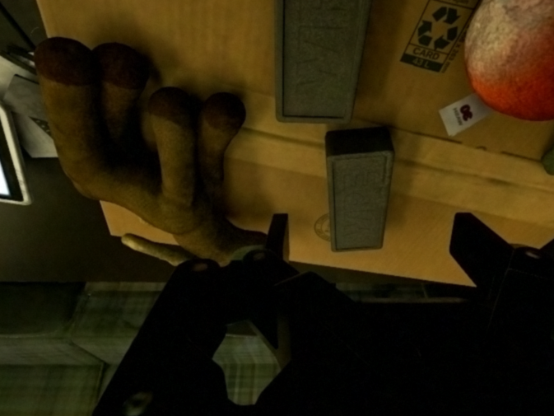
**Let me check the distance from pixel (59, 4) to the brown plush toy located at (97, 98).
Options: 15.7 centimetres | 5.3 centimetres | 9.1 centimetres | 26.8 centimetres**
5.3 centimetres

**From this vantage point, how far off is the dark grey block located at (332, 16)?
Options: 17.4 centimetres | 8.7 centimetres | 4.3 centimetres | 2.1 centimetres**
17.4 centimetres

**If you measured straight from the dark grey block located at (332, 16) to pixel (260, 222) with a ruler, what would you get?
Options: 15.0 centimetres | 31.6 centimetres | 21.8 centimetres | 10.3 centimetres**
21.8 centimetres

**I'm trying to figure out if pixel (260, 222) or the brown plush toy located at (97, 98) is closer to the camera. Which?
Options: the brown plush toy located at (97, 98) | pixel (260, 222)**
the brown plush toy located at (97, 98)

